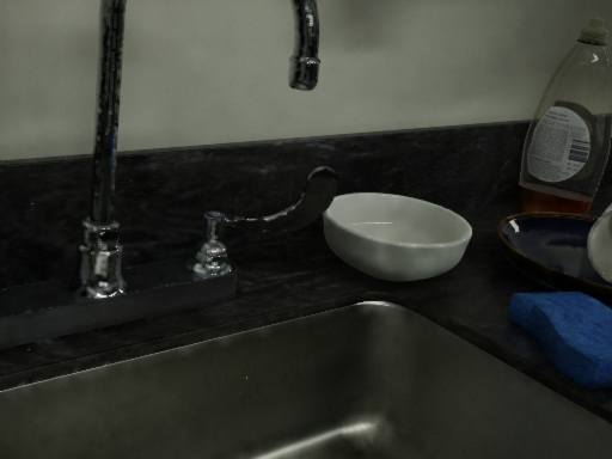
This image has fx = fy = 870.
The distance from the camera to the spot at pixel (204, 38) is 72.4 cm.
From the lens, the tap spout @ (104, 75) is about 59.0 cm away.
The distance between the lens and the white bowl @ (369, 245) is 74.3 cm.
Comparing how far the tap handle @ (319, 194) and the spot at pixel (502, 214) are from the camera, the farther is the spot at pixel (502, 214).
